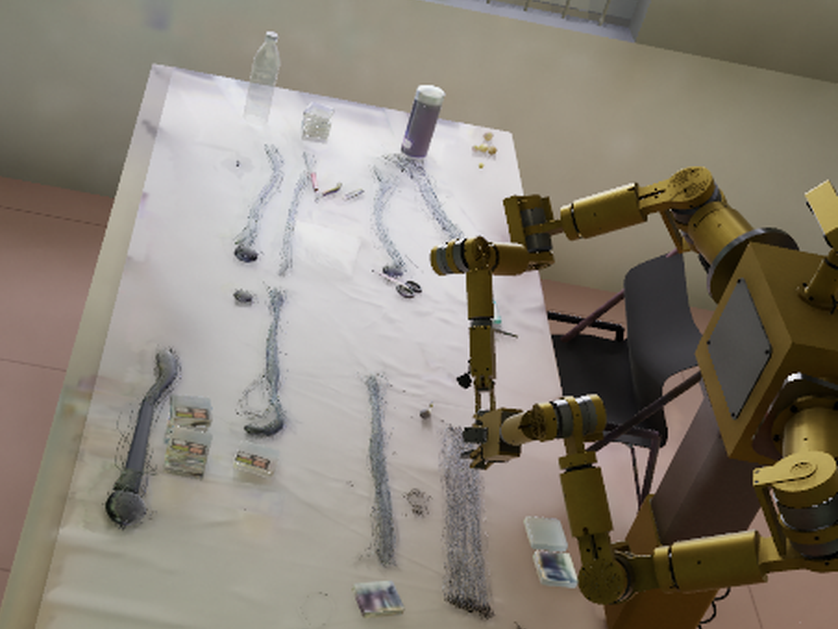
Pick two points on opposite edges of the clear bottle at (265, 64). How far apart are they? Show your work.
Actual size ≈ 24.4 cm
Edge pixels: (254, 123), (272, 31)
Size in pixels = √((272 - 254)² + (123 - 31)²) = 94 px
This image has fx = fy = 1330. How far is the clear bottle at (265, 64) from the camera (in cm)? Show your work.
Distance from the camera = focal length × actual size / size in pixels = 1330 × 24.4 / 94 = 345.2 cm
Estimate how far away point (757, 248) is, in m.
2.337
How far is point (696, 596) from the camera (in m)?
2.601
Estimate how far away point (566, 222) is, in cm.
269.5
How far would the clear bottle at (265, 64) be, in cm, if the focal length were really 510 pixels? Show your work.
Distance from the camera = focal length × actual size / size in pixels = 510 × 24.4 / 94 = 132.4 cm
